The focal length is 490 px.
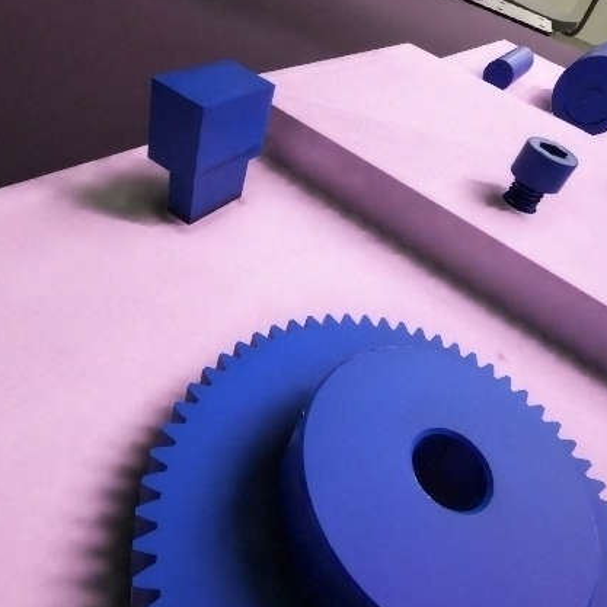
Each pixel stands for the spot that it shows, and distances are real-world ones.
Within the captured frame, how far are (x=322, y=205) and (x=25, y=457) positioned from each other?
81mm

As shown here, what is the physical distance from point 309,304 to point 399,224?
0.115 feet

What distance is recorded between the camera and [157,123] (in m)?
0.088

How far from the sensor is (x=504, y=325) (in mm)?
105

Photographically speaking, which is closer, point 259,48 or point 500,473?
point 500,473

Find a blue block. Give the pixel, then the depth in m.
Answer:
(223, 98), 0.084 m

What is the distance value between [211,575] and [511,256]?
3.26 inches

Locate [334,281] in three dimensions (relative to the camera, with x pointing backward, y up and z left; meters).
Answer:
(-0.100, 0.005, -0.006)

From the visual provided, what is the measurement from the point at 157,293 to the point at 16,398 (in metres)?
0.027

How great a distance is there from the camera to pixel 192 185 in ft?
0.298

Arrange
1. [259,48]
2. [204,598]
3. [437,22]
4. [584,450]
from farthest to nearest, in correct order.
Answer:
[437,22], [259,48], [584,450], [204,598]

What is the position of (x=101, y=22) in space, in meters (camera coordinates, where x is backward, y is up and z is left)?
(-0.177, 0.102, 0.073)

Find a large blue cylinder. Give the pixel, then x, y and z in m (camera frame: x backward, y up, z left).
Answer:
[590,90], at (-0.200, 0.090, -0.121)

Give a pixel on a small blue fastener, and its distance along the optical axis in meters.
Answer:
(548, 159), 0.103 meters

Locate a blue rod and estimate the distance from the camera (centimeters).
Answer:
(498, 72), 21.9 centimeters

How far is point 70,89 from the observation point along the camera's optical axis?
0.138 metres

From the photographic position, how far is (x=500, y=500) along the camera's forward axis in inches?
2.00

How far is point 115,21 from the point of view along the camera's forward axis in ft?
0.594

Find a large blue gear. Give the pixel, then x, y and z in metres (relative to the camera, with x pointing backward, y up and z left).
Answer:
(389, 588), at (-0.042, -0.024, -0.007)

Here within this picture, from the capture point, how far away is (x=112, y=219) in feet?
0.315

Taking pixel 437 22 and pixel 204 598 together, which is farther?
pixel 437 22

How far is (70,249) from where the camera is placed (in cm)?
8.8
